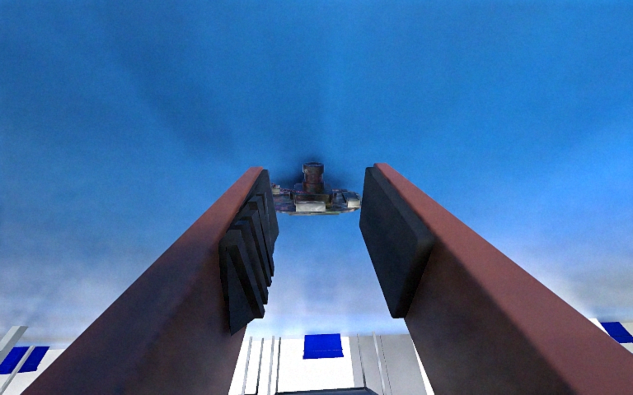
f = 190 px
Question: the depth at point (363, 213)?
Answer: 6.8 cm

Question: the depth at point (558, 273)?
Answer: 39.7 cm

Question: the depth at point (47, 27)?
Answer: 7.1 cm

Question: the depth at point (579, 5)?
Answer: 7.1 cm

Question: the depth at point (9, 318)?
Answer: 60.3 cm

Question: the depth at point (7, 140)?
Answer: 10.7 cm

